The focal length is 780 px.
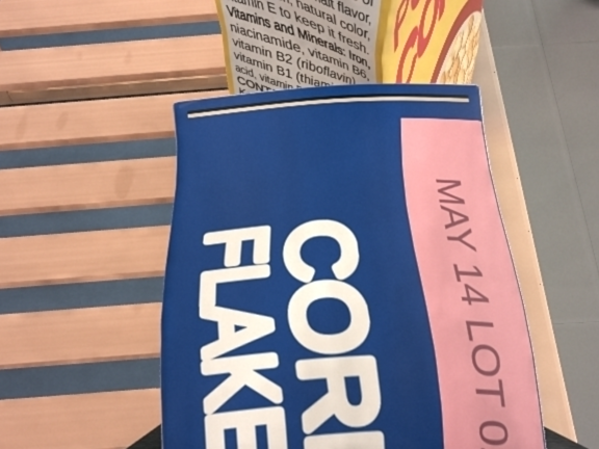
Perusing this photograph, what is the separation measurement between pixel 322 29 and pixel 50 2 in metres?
0.190

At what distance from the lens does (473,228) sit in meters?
0.084

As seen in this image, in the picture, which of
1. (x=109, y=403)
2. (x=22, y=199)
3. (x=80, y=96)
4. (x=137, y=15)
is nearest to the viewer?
(x=109, y=403)

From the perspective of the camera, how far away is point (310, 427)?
7.2 centimetres

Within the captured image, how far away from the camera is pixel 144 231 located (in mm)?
247

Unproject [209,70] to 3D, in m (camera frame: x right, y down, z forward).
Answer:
(-0.032, -0.056, 0.280)

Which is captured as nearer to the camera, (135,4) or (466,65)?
(466,65)

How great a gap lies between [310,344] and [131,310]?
0.166 meters

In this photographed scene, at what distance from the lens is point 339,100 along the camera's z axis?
9.3 centimetres

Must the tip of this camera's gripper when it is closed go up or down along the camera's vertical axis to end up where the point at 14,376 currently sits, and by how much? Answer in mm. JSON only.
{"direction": "down", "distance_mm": 47}

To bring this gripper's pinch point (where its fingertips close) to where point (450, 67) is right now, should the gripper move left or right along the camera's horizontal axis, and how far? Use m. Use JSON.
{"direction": "right", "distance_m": 0.035}

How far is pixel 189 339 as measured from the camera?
79 mm

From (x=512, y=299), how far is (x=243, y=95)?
0.040 metres

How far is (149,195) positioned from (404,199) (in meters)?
0.179

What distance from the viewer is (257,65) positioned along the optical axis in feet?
0.540

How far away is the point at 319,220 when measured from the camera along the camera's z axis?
0.084 meters

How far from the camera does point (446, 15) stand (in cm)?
18.8

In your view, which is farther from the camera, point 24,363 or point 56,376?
point 56,376

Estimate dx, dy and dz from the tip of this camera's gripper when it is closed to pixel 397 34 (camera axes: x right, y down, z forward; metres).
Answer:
(0.013, -0.068, 0.042)

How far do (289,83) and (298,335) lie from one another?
3.80 inches

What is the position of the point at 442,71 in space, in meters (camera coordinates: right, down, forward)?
(0.037, -0.040, 0.203)

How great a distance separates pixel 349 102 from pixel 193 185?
2.1 cm

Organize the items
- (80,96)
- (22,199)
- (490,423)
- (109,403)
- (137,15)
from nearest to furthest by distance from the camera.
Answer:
(490,423), (109,403), (22,199), (137,15), (80,96)

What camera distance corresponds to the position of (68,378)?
15.83 inches

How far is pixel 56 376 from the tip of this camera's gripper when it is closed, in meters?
0.328

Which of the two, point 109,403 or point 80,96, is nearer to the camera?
point 109,403

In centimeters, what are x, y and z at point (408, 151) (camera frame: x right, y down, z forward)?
(1.2, -0.8, 8.9)
